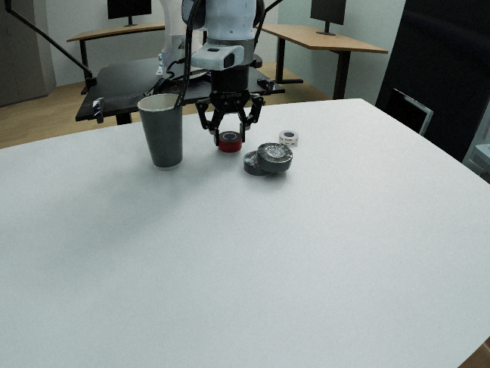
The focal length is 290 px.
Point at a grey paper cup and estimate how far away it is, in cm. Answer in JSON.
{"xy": [165, 157], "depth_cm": 52.9}
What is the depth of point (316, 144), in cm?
68.1
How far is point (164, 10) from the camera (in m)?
0.761
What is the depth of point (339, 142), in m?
0.696
